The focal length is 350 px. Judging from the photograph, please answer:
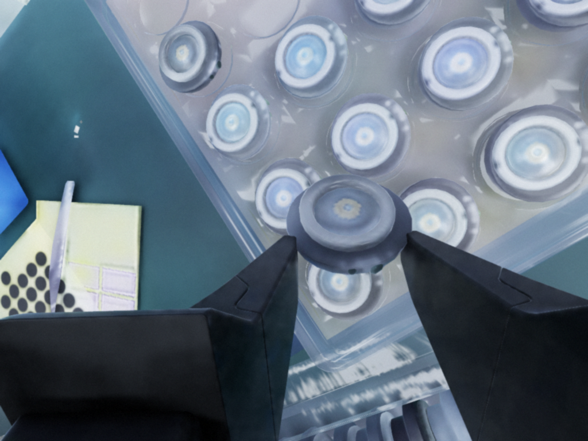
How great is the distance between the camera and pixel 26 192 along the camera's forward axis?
0.291 meters

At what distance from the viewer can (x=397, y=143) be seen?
160mm

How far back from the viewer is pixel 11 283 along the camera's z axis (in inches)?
11.65

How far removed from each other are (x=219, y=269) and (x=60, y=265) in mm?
136

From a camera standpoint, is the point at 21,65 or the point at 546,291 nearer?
the point at 546,291

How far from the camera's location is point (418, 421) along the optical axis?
0.169 metres

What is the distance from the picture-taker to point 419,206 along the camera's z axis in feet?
0.514

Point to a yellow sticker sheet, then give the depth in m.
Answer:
(92, 243), 0.267 m

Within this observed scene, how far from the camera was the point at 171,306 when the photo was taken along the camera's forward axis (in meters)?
0.250

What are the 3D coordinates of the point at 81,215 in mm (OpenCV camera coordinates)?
(-163, -4, 270)

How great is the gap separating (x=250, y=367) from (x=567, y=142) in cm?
15.0

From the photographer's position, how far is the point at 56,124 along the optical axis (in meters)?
0.278

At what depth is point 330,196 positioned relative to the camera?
0.116 m

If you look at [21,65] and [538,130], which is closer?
[538,130]

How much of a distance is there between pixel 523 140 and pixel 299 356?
6.59 inches

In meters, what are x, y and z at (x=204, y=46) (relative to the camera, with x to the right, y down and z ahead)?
(-0.047, -0.092, 0.186)

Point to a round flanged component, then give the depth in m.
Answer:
(365, 210), 0.110 m

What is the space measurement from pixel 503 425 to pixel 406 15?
0.159 meters

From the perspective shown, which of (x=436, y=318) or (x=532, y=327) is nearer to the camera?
(x=532, y=327)
